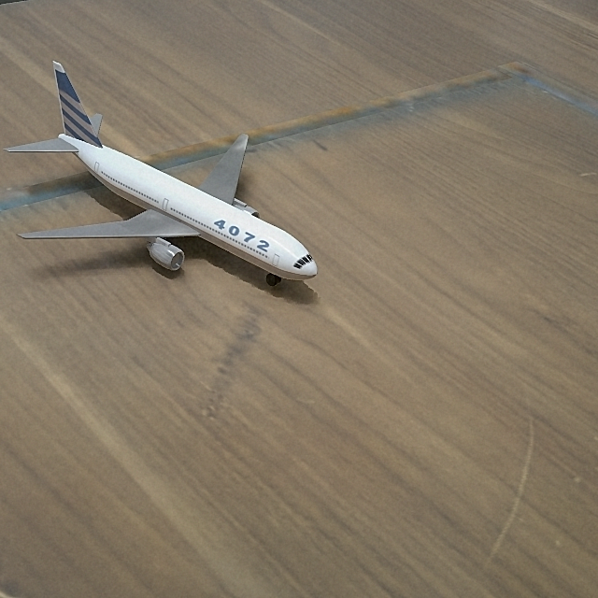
1. what is distance of the toy aeroplane @ 174,204 to the camera
A rough figure will do.
45 cm.
2. what is distance of point 266,416 to the camera
A rough figure will do.
38 cm.
3. what is distance of point 33,368 to the camera
A rough figure will do.
39 cm.
4. what is distance of point 49,550 to the camera
A rough figure will do.
32 cm.
5. what is distance of point 349,424 to the camera
A rough figure will do.
38 cm.
6. what is distance of point 574,520 to the camera
A rough figure will do.
35 cm.
7. Estimate the distance from the camera to point 241,185. A rough figure will do.
51 cm.
8. So is point 340,122 further from the camera than 100 cm, would you say? Answer yes or no.
No.
